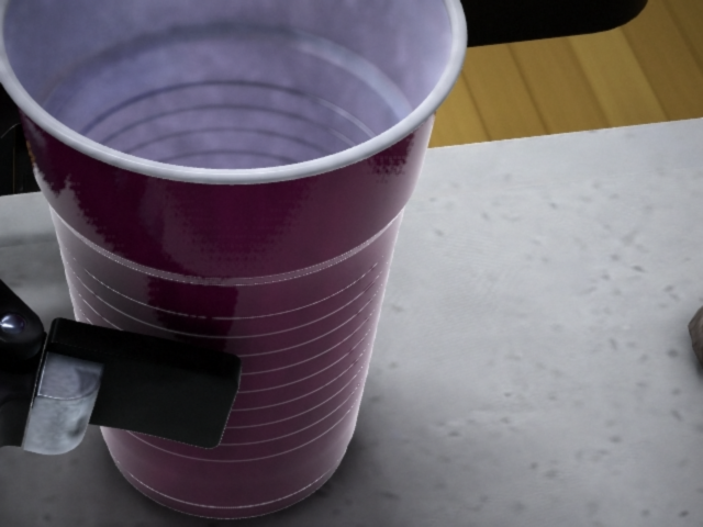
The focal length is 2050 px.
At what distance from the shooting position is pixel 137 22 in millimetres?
439

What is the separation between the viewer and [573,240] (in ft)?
1.739

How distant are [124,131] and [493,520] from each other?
0.120 metres

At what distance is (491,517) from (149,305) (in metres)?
0.106

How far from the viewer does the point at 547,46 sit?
1962mm

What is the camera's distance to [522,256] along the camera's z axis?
0.525m

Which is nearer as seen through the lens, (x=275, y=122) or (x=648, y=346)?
(x=275, y=122)

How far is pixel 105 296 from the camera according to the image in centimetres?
41.0

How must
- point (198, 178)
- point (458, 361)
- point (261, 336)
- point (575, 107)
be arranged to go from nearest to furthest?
point (198, 178) → point (261, 336) → point (458, 361) → point (575, 107)

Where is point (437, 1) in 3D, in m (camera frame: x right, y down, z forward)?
(0.017, -0.052, 0.409)

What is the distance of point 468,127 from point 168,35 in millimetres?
1436

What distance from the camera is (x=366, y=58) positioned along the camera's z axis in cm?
43.8

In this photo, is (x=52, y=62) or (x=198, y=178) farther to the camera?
(x=52, y=62)

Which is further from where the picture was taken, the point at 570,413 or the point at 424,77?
the point at 570,413

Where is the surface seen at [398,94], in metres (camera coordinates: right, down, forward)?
(0.010, -0.035, 0.432)

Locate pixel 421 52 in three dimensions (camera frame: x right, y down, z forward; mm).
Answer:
(14, -43, 420)

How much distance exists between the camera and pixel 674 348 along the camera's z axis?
1.653 ft

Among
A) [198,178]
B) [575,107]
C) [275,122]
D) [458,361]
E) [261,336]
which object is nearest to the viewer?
[198,178]

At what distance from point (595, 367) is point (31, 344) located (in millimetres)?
166

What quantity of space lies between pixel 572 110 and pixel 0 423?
1.546m

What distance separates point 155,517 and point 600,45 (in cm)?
155.8

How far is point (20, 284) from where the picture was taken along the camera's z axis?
20.06 inches

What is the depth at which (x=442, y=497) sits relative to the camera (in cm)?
46.7
